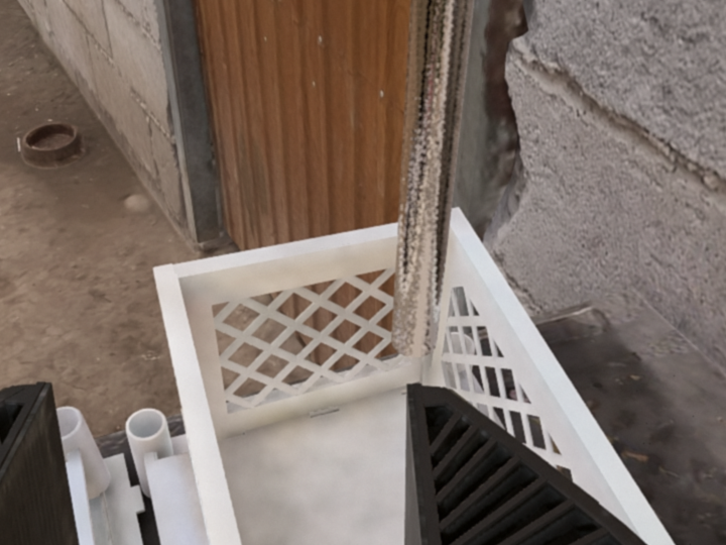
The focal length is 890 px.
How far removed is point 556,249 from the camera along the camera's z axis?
65.9 centimetres

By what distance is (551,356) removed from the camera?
349 mm

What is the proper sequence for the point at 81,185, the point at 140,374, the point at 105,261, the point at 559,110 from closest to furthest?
1. the point at 559,110
2. the point at 140,374
3. the point at 105,261
4. the point at 81,185

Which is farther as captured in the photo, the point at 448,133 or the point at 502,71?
the point at 502,71

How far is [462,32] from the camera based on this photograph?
0.715 feet

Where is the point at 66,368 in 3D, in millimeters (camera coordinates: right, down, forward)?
(-509, 165, 1513)

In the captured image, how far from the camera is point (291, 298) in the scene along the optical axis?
4.788 feet

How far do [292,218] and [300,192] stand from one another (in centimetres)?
7.7

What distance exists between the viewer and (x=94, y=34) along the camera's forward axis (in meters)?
1.938

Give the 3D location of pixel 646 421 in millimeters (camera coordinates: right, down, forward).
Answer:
(164, 86, 514)

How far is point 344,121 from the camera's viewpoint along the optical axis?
1035mm

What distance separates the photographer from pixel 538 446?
50.0 centimetres

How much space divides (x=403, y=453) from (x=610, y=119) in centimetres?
25.9

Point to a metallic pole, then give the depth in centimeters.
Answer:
(422,237), 26.1 centimeters

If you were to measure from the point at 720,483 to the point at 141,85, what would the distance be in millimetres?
1474

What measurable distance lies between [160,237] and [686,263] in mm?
1426

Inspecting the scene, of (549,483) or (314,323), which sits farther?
(314,323)

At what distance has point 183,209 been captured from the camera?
1758 mm
